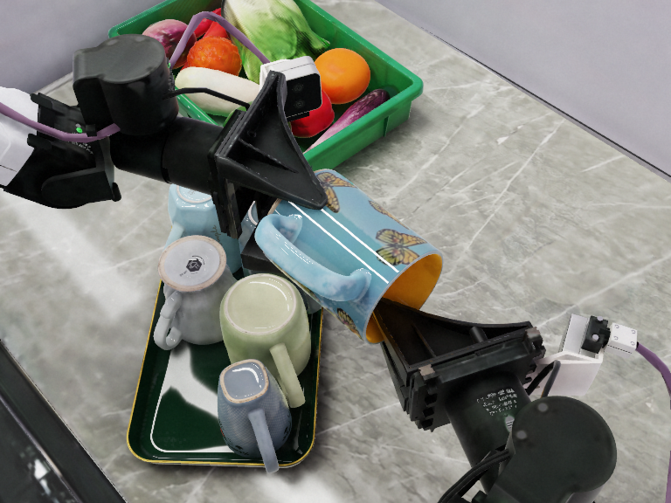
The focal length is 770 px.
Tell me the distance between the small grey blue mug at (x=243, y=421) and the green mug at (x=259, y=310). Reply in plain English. The direct distance between the small grey blue mug at (x=243, y=421) and the green mug at (x=259, y=310) works out to 0.107 m.
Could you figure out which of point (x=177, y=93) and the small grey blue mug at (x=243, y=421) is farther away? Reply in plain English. Of point (x=177, y=93) and the small grey blue mug at (x=243, y=421), the one farther from the camera is the small grey blue mug at (x=243, y=421).
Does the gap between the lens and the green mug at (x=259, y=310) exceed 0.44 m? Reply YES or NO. YES
